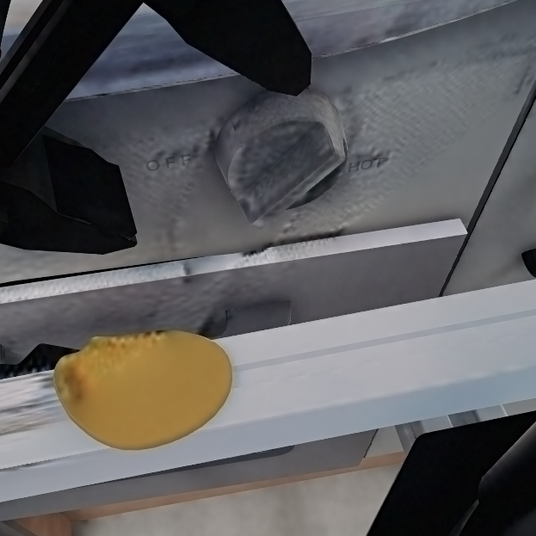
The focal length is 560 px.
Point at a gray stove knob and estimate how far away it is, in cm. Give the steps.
Location: (308, 143)
Endpoints: (225, 180), (340, 117)
Span in the image = sqrt((340 - 225)^2 + (180 - 117)^2) = 131 px
Physical span: about 4.0 cm
Distance = focal length * physical span / span in the image = 560 * 4.0 / 131 = 17.1 cm
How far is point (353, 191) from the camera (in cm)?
21.3
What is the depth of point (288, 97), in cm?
16.8
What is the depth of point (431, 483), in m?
0.089
